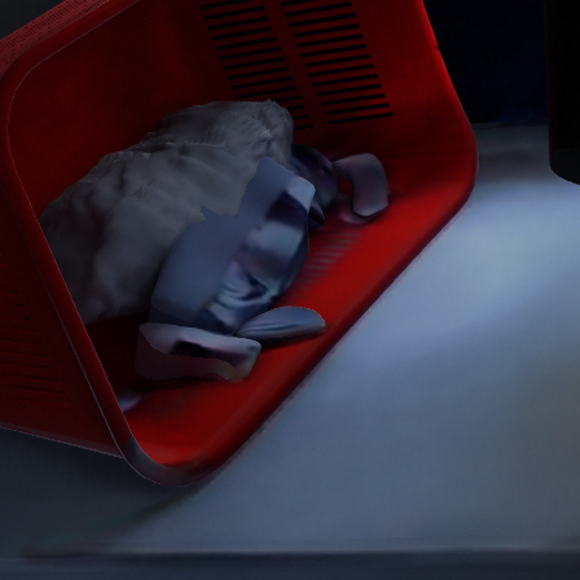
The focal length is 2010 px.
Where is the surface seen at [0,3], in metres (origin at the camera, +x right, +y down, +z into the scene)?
(-0.356, -0.353, 2.470)

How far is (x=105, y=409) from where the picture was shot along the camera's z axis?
4.686 ft

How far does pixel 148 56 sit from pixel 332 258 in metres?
0.272

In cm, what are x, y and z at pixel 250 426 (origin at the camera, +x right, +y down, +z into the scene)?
(-3.0, 10.3, 154.0)

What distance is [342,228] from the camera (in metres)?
1.809

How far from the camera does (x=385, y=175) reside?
187.0 centimetres

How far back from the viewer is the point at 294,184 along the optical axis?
1.766m

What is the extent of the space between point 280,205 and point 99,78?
8.14 inches

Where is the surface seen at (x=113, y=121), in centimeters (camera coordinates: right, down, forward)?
(-15.9, -15.2, 181.1)

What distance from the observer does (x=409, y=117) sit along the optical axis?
1.867 m

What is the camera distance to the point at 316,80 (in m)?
1.882

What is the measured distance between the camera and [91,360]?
4.656 feet

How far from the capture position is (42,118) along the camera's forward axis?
5.699 ft

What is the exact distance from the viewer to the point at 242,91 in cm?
191.1

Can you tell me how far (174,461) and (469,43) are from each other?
66.1 centimetres
